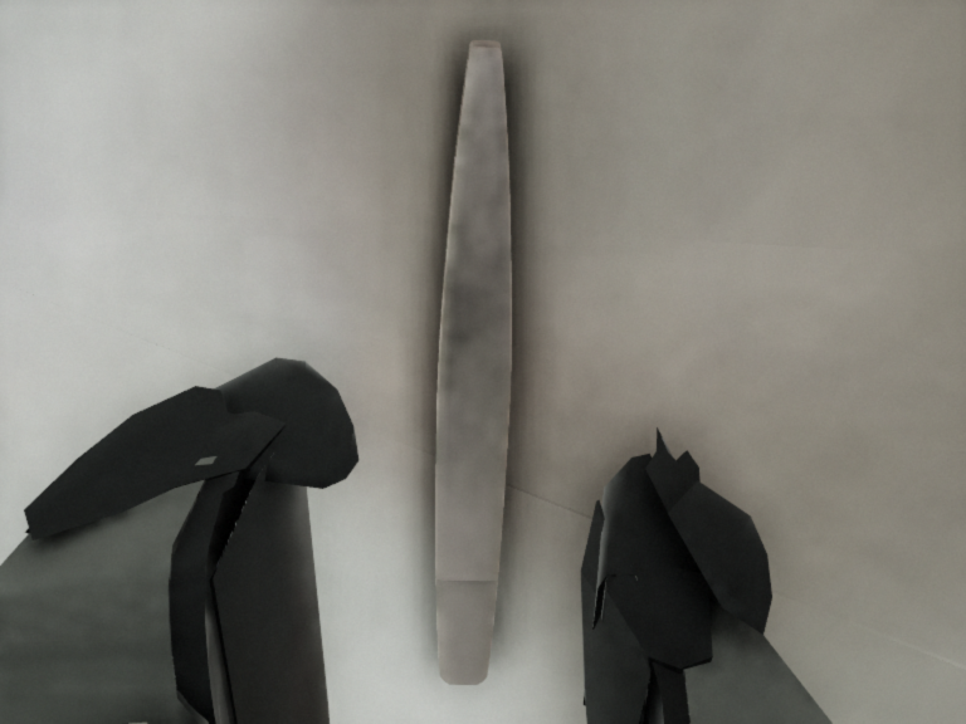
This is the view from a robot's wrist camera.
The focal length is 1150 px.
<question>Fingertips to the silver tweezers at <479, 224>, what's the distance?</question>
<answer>1.3 inches</answer>
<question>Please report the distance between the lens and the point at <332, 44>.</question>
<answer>5.1 inches</answer>
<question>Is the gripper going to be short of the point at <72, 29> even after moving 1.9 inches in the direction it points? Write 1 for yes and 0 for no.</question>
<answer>0</answer>
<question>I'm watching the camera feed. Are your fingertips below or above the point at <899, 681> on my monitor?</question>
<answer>above</answer>
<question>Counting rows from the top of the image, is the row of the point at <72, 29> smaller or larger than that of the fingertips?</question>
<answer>smaller</answer>
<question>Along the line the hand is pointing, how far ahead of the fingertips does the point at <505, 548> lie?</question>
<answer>0.5 inches</answer>
